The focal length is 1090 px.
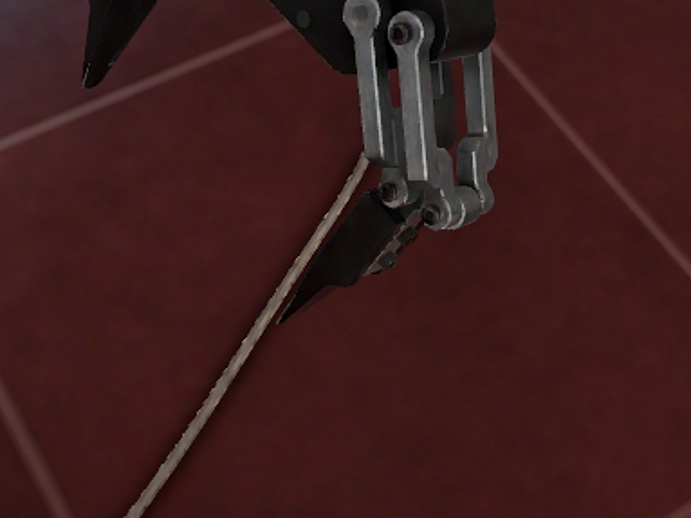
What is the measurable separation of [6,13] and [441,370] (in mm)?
377

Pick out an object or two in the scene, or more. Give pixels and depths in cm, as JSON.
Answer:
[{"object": "thin cable", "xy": [136, 515], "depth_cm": 56.1}]

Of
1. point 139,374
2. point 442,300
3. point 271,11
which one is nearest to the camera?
point 139,374

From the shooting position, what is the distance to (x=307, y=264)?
0.66m

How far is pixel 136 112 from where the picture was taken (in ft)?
2.29

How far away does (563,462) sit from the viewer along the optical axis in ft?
2.02

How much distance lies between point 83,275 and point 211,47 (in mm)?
192

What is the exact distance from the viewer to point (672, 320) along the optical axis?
0.67m

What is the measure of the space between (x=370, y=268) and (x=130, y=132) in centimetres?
42.2

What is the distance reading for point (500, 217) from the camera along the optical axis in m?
0.69

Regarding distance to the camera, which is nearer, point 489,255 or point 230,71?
point 489,255

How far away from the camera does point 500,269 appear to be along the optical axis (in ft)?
2.21

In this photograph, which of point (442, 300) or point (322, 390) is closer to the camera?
point (322, 390)

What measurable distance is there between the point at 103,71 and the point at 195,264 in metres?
0.30

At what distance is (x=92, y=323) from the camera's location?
0.62m

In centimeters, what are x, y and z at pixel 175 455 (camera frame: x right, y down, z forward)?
(-9.1, 10.6, 58.0)

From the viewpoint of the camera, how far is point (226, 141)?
27.44 inches

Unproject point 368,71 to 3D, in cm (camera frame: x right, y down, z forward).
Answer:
(0.6, -4.6, 27.1)
